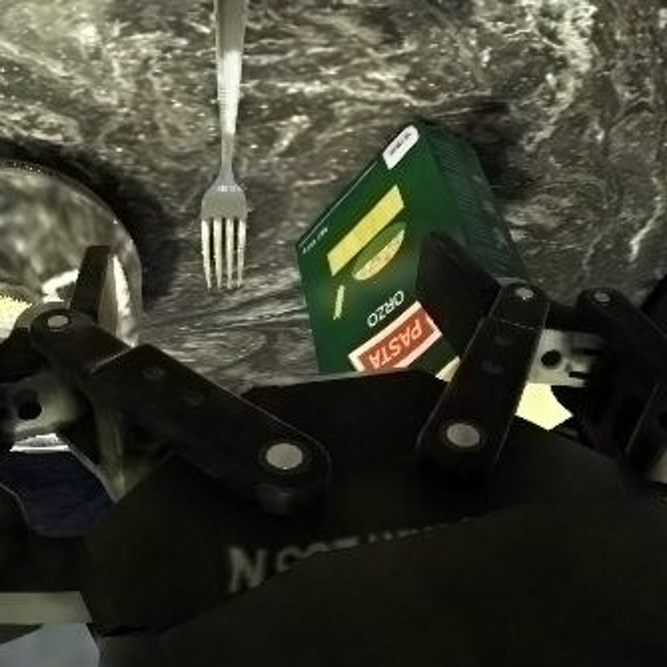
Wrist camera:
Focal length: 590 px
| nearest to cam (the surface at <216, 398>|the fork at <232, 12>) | the surface at <216, 398> |
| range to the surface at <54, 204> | 25 cm |
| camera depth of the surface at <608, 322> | 12 cm |
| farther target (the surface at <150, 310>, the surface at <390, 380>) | the surface at <150, 310> |
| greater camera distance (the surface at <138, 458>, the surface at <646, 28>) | the surface at <646, 28> |
